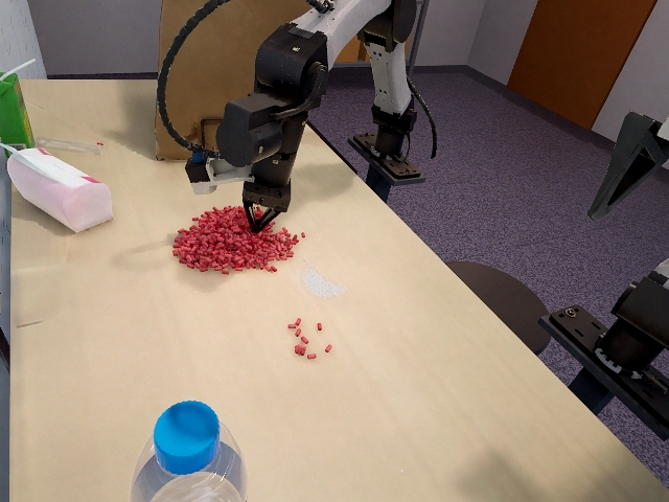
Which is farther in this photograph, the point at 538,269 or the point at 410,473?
the point at 538,269

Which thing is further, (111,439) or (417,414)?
(417,414)

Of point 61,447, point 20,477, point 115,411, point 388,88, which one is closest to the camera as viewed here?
point 20,477

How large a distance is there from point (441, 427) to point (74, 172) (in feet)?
2.025

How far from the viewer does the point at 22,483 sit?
40.5 centimetres

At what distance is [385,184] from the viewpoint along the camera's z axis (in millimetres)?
1072

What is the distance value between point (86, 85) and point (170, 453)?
1147mm

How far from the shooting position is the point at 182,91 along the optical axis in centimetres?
81.5

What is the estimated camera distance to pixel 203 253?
66.9 centimetres

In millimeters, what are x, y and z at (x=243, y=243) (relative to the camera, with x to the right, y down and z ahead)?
(-140, -12, 694)

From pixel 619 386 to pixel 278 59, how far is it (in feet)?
2.000

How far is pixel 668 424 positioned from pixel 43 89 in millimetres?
1325

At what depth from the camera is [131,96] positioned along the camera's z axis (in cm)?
109.0

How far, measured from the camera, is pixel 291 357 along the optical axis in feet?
1.841

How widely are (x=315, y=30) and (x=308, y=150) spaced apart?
0.470 metres

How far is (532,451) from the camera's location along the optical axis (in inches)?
20.18

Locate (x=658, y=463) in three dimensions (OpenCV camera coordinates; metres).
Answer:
(0.991, 0.652, 1.387)

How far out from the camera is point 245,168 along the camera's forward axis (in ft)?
2.086

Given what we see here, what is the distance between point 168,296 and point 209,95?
419mm

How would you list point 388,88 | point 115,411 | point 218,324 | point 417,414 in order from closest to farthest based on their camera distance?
point 115,411, point 417,414, point 218,324, point 388,88

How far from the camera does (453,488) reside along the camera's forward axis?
464 mm

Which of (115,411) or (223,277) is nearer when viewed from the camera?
(115,411)

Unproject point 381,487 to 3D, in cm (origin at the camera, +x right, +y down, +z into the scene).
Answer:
(4.7, 23.7, 45.3)
